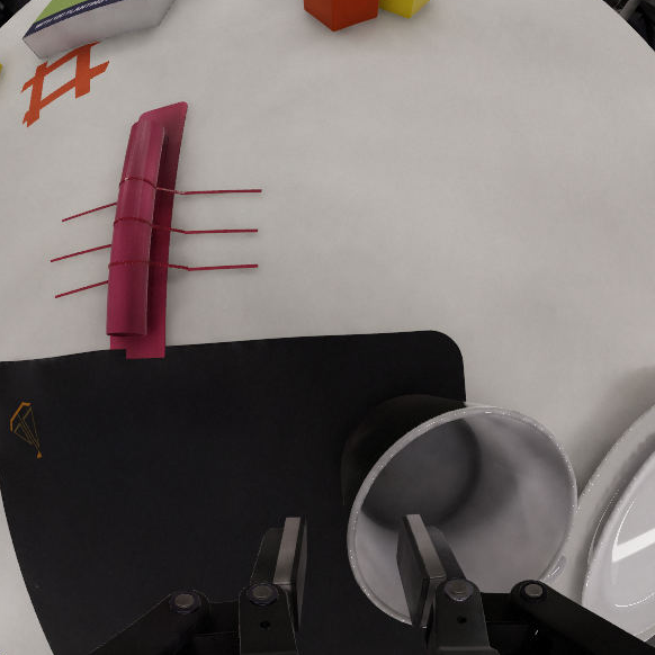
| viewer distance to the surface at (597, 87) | 24 cm |
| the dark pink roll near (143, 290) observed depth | 21 cm |
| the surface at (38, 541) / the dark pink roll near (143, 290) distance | 23 cm |
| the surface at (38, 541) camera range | 20 cm |
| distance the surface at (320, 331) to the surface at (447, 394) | 9 cm |
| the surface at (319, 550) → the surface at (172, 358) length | 15 cm |
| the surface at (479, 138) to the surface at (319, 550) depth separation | 3 cm |
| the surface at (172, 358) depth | 22 cm |
